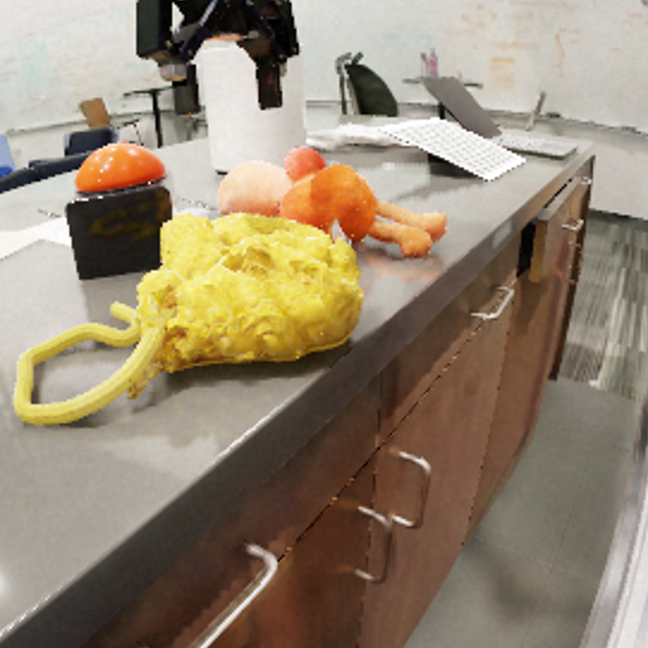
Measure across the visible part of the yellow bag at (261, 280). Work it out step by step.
Physical span: about 15.1 cm
Edge pixels: (134, 312), (356, 258)
Apparent span = sqrt((356 - 134)^2 + (312 - 258)^2) = 228 px
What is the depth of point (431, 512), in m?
0.77
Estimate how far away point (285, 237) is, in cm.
35.4
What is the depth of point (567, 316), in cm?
177.3
